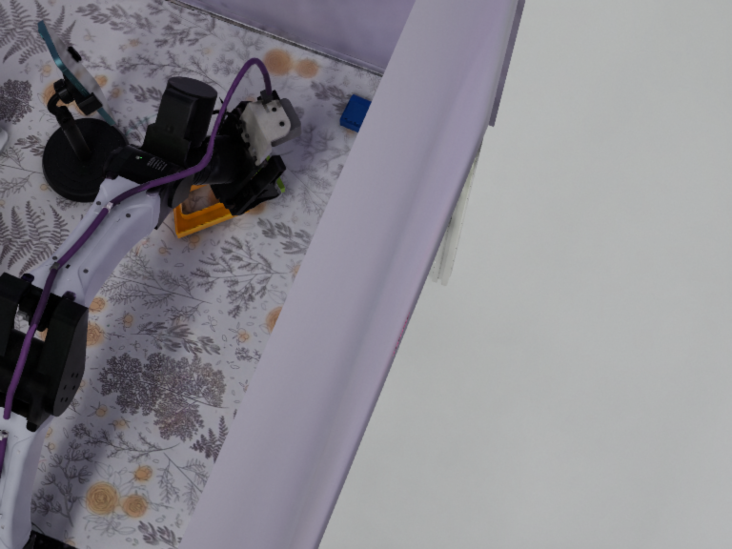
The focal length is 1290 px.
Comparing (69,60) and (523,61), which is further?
(523,61)

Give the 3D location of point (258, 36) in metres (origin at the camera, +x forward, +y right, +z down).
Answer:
(1.724, -0.143, -0.317)

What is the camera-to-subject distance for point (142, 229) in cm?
136.0

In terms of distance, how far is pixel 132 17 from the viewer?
1.730 meters

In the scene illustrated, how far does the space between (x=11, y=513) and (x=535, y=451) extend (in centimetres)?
119.9

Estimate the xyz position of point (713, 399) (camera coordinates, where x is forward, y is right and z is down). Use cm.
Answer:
(236.0, 63.5, 22.9)

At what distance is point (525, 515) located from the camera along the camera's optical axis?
2296 millimetres

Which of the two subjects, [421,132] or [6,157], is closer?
[421,132]

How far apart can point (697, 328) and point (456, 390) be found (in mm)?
466

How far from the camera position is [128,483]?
155.0cm

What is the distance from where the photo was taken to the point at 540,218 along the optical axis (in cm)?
245.9

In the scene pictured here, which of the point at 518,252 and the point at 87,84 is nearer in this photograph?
the point at 87,84

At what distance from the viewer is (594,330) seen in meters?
2.396

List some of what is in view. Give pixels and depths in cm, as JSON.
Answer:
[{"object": "teal phone", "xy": [75, 68], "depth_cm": 145.7}]

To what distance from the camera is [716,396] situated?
2362 millimetres

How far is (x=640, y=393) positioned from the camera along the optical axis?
2.363 meters

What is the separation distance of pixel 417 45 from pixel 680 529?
1.717 metres

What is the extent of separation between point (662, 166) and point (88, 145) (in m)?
1.253
